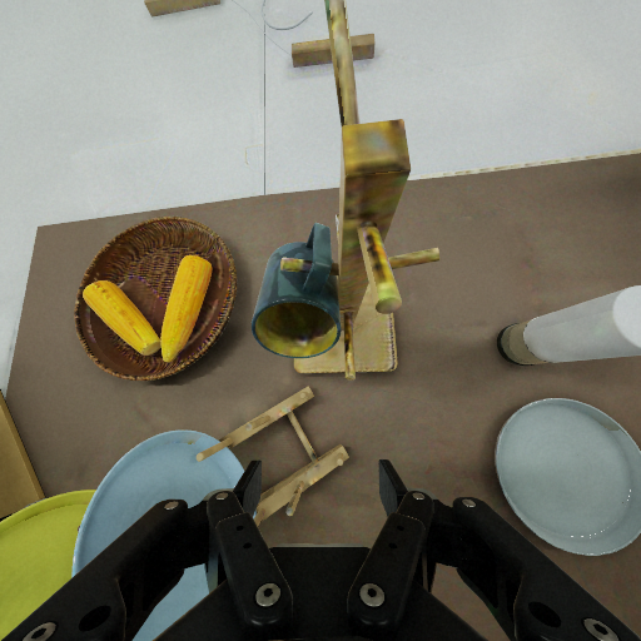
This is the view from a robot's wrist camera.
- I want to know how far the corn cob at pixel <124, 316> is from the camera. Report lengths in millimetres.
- 408 mm
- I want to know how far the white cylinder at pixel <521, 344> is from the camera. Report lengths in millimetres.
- 348 mm
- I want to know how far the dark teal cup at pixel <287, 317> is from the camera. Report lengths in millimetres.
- 290 mm
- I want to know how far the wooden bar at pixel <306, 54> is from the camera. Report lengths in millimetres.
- 549 mm
